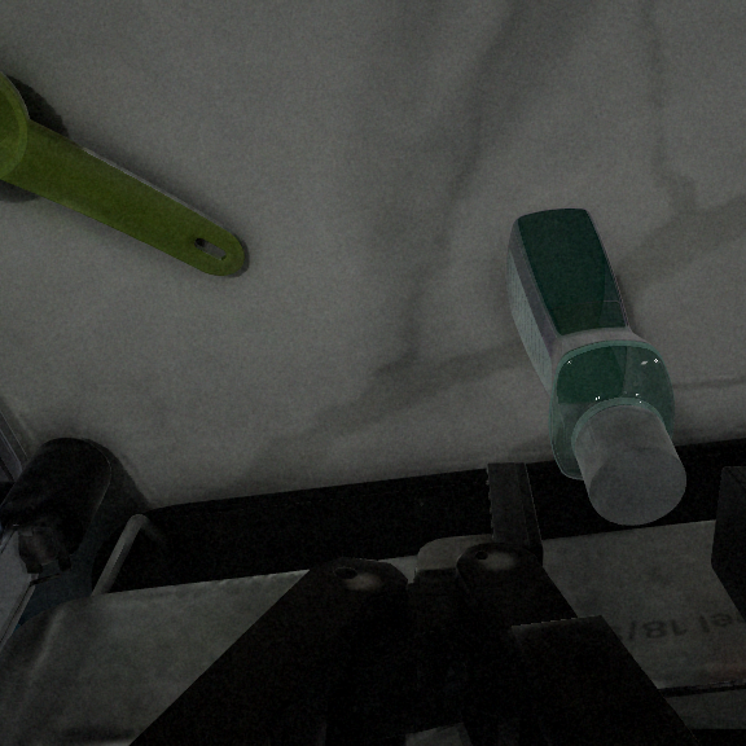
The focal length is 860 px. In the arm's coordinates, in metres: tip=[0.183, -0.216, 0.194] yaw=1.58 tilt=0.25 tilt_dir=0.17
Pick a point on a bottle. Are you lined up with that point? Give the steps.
Bottle: pixel (617, 367)
Where the gripper would land: (531, 272)
Gap right in the image ≈ 0.014 m
Gap up in the image ≈ 0.000 m
Image right, in the arm's axes = (cos(yaw), sin(yaw)) = (cos(1.58), sin(1.58)) = (-0.009, 1.000)
Image up, in the arm's axes = (-sin(yaw), cos(yaw)) = (-1.000, -0.009)
Move = gap right · image right + gap up · image up = 0.014 · (-0.009, 1.000) + 0.000 · (-1.000, -0.009) = (0.000, 0.014) m
New position = tip + move = (0.183, -0.216) + (0.000, 0.014) = (0.183, -0.202) m
Distance to move = √(0.000² + 0.014²) = 0.014 m
Lined up (within 0.02 m)? 0.014 < 0.02, so yes
